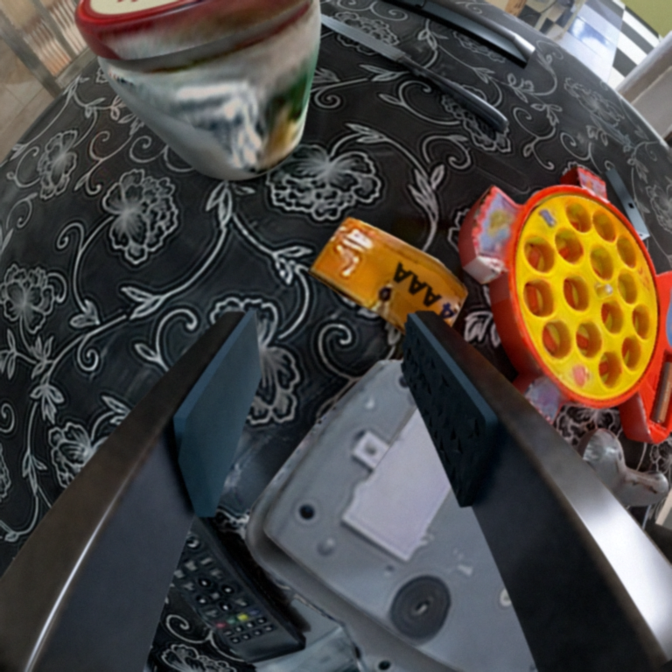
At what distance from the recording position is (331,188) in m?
0.200

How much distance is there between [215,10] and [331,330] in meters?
0.158

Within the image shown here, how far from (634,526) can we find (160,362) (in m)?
0.209

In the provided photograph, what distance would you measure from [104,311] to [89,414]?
6.6cm

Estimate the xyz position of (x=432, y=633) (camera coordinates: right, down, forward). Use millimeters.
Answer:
(38, 118, 99)

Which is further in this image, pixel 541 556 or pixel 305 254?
pixel 305 254

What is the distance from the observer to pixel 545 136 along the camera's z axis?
214mm

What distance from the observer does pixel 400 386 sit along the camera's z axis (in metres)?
0.150

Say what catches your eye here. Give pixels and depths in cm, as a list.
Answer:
- knife (455, 90): 20.3 cm
- orange battery packet (362, 278): 18.7 cm
- remote control (515, 51): 21.2 cm
- black remote (204, 560): 15.0 cm
- copper-coloured battery (662, 395): 16.8 cm

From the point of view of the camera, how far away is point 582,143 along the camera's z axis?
21.6cm

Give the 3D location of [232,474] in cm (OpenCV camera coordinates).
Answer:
(-5.8, 7.8, 17.9)

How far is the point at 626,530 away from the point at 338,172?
217 millimetres

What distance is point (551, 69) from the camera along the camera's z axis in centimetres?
22.7

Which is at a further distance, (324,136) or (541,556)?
(324,136)

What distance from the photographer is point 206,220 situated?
7.66 inches

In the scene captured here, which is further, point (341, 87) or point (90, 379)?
point (341, 87)

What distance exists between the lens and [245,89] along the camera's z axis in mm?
111

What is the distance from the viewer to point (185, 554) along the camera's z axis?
151mm
